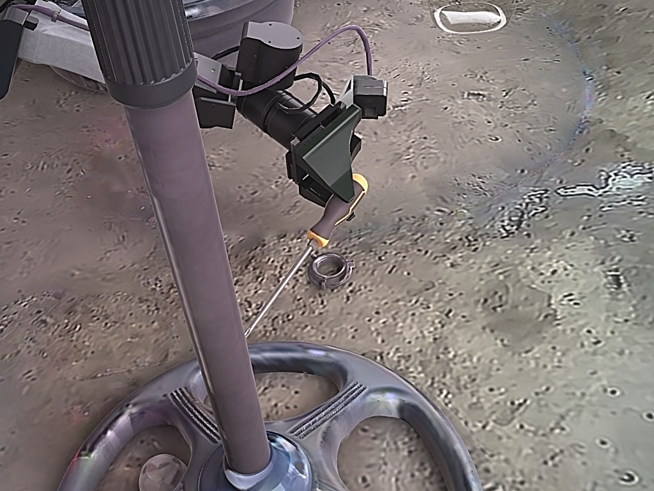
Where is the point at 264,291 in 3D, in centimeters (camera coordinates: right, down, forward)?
(-7.6, 5.7, 100.3)

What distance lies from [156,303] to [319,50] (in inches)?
23.30

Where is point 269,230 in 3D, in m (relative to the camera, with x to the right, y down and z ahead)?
(-0.075, -0.020, 1.080)

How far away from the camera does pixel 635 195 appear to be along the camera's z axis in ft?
3.56

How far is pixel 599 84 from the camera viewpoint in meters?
1.27

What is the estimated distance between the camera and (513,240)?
104.0 centimetres

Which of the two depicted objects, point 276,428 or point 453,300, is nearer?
point 276,428

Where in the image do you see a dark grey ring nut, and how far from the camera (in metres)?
[326, 283], 1.000 metres

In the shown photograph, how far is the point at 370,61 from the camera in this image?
1.03 m

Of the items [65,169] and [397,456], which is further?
[65,169]

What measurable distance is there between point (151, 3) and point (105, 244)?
0.74 m

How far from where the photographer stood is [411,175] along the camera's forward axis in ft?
3.75

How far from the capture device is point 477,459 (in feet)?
2.70

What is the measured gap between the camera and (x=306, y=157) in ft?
3.02

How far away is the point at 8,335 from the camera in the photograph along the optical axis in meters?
0.98

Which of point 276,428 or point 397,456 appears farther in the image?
point 397,456

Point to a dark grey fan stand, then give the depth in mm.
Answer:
(288, 460), 725 mm

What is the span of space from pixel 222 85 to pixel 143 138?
0.57 metres

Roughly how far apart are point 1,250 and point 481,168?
66.0cm
